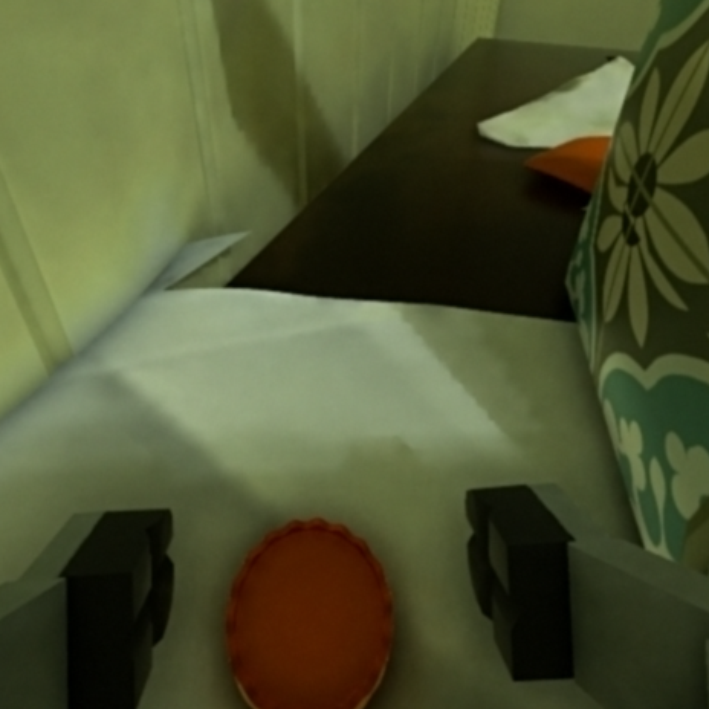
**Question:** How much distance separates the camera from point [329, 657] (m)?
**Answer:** I'd say 0.107 m.

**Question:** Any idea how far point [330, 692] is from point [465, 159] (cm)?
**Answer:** They're about 25.4 cm apart.

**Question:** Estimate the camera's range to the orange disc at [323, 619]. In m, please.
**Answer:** Maybe 0.111 m.

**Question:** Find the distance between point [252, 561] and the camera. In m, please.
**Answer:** 0.115 m or so.

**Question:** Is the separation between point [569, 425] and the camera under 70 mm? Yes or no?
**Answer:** No.

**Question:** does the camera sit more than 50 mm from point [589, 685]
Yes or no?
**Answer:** Yes.

